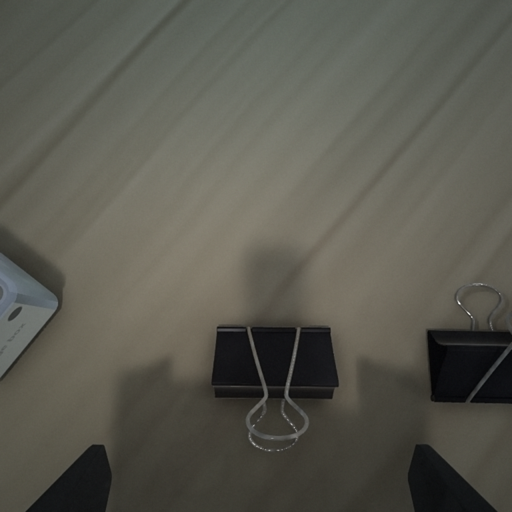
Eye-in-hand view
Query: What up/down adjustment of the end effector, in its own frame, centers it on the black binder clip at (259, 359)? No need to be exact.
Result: Down 2 centimeters
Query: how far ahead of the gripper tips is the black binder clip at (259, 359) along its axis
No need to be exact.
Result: About 6 centimeters
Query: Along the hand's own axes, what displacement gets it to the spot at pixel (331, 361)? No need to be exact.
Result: Right 3 centimeters, then down 2 centimeters, then forward 6 centimeters
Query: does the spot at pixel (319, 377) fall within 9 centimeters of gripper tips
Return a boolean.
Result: True
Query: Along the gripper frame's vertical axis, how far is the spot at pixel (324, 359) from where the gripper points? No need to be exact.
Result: Down 2 centimeters
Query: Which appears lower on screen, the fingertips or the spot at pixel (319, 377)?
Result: The fingertips
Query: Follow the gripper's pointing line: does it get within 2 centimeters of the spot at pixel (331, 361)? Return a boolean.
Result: False
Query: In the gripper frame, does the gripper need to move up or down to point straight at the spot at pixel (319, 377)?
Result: Down
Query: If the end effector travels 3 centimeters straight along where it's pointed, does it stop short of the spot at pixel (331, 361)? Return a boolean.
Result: True
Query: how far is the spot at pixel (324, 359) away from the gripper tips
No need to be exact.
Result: About 7 centimeters
